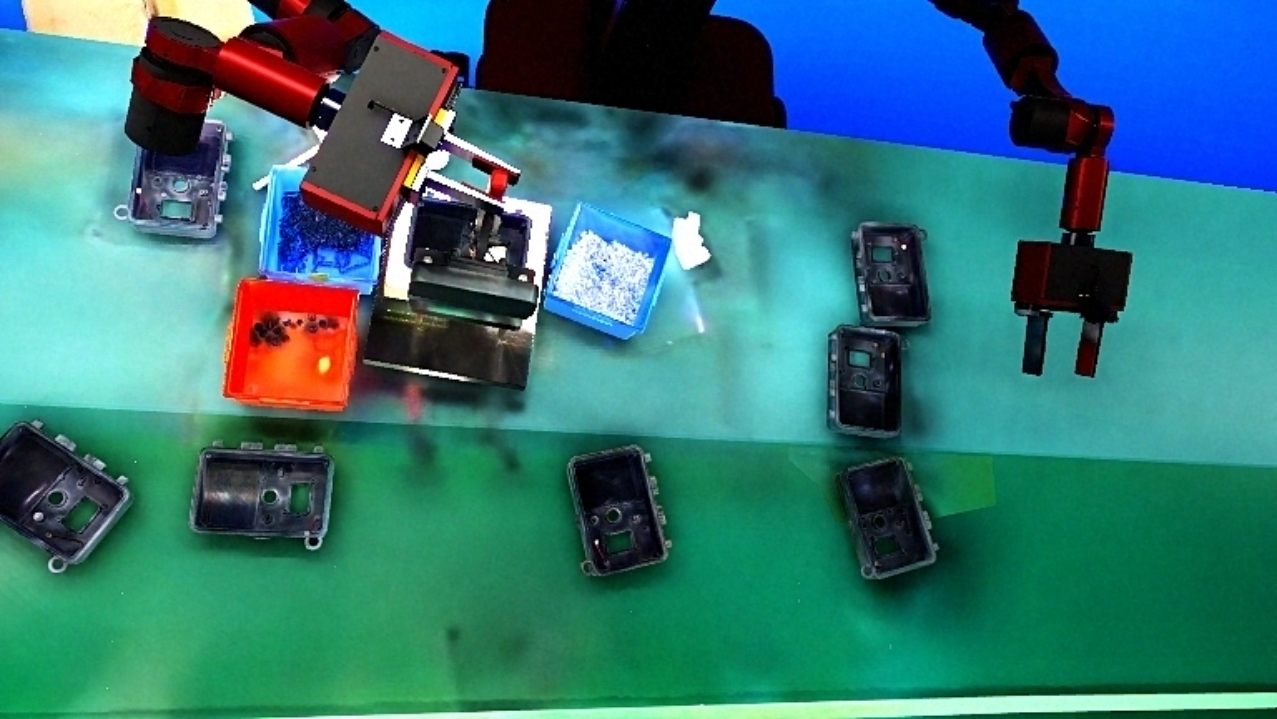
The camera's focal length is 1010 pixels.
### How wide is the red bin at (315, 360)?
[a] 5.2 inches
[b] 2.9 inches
a

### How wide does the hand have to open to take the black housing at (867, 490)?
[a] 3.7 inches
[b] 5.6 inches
a

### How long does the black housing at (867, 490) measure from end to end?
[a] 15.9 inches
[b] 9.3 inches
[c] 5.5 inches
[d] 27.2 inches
c

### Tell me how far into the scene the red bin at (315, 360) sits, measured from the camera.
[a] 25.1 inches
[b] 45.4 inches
b

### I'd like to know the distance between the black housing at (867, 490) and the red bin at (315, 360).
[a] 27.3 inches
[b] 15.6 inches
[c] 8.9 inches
a

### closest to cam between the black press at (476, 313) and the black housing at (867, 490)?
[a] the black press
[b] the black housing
a

